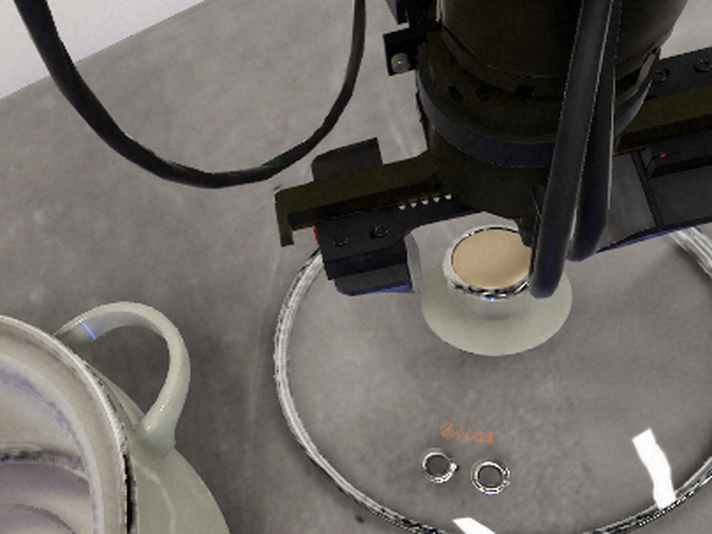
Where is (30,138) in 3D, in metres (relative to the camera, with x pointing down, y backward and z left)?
(-0.112, -0.592, 0.284)

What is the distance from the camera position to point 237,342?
1.346ft

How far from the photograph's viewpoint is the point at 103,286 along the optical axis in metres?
0.460

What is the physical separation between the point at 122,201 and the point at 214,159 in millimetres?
76

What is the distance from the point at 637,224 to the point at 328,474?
0.174 m

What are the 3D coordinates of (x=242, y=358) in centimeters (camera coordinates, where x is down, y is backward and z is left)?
(5.4, -40.2, 6.8)

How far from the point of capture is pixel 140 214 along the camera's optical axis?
502 mm

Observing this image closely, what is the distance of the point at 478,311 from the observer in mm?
337

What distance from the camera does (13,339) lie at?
0.873 feet

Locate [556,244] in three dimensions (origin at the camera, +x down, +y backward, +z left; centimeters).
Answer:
(-0.4, -15.7, -4.2)

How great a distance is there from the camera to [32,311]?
1.497ft

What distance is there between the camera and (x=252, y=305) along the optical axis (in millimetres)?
427

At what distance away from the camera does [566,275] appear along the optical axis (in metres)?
0.360

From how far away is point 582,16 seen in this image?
0.139 metres

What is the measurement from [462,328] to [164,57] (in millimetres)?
424
